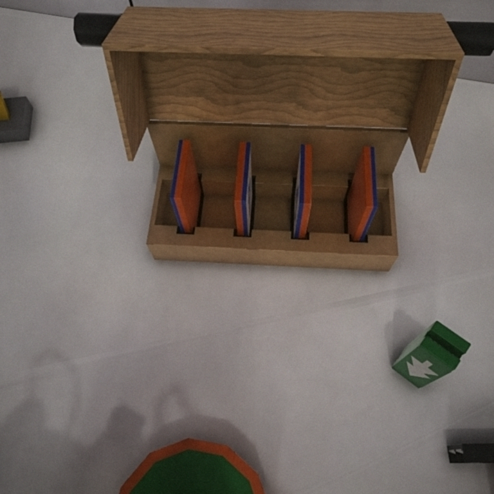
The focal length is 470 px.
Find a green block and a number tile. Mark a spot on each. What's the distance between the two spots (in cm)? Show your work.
Green block: pixel (436, 346), depth ~ 28.3 cm
Number tile: pixel (357, 213), depth ~ 34.6 cm
Difference in the image plane ~ 9.0 cm
Depth difference = 34.6 - 28.3 = 6.3 cm
Distance = sqrt(difference in the image plane**2 + depth difference**2) = sqrt(9.0**2 + 6.3**2) = 11.0 cm
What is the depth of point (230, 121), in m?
0.34
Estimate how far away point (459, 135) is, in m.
0.43
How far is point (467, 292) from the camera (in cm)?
37.0
